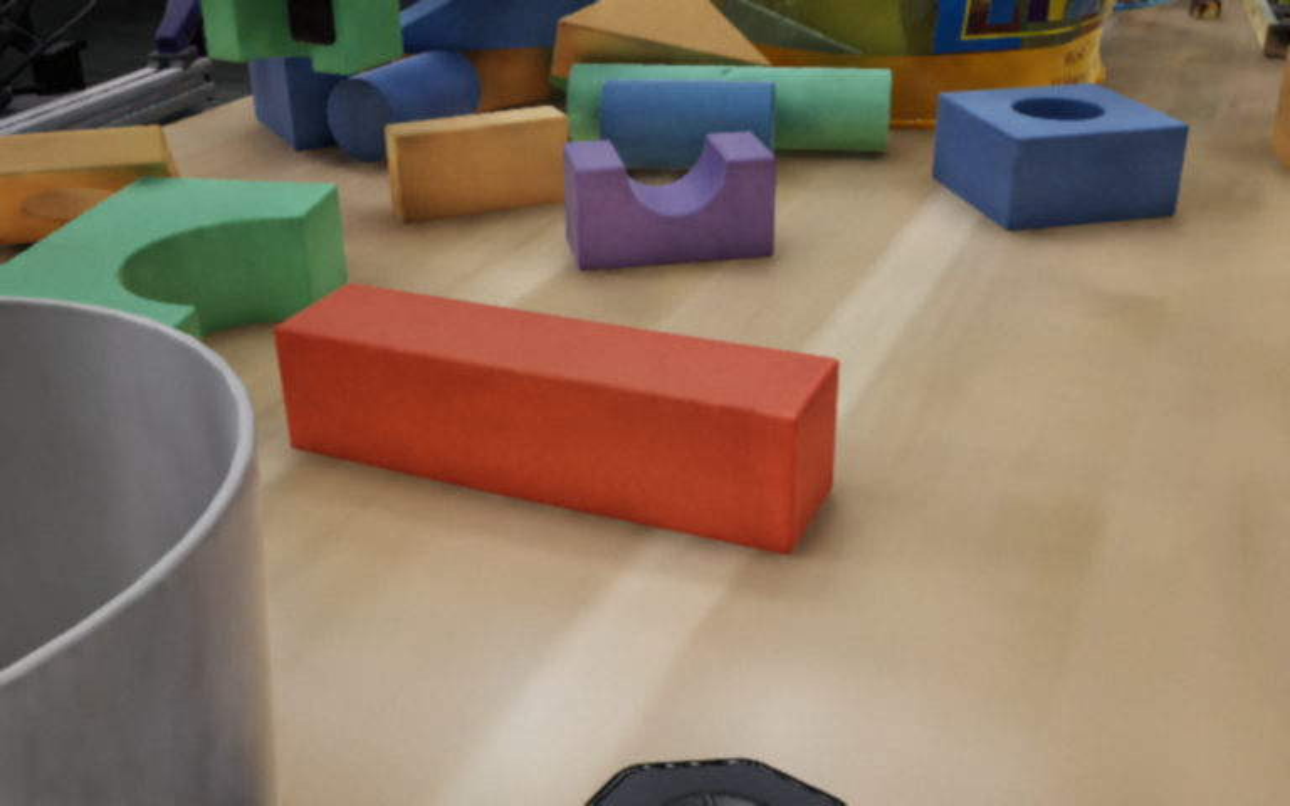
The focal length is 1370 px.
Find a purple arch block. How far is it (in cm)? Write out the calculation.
Location: (654, 222)
Edges: (564, 207), (775, 194)
Size in pixels = √((775 − 564)² + (207 − 194)²) = 211 px
Physical size ≈ 8.0 cm
Depth = focal length × physical size ÷ size in pixels = 1370 × 8.0 ÷ 211 = 51.9 cm
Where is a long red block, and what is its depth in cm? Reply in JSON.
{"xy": [707, 435], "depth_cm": 33.0}
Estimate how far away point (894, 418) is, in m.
0.40
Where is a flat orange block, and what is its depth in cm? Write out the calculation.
Location: (450, 170)
Edges: (473, 114), (485, 212)
Size in pixels = √((485 − 473)² + (212 − 114)²) = 99 px
Physical size ≈ 4.1 cm
Depth = focal length × physical size ÷ size in pixels = 1370 × 4.1 ÷ 99 = 56.7 cm
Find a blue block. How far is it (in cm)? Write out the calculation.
Location: (1038, 141)
Edges: (932, 164), (1185, 148)
Size in pixels = √((1185 − 932)² + (164 − 148)²) = 254 px
Physical size ≈ 10.5 cm
Depth = focal length × physical size ÷ size in pixels = 1370 × 10.5 ÷ 254 = 56.6 cm
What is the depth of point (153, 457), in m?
0.17
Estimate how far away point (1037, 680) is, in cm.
29.2
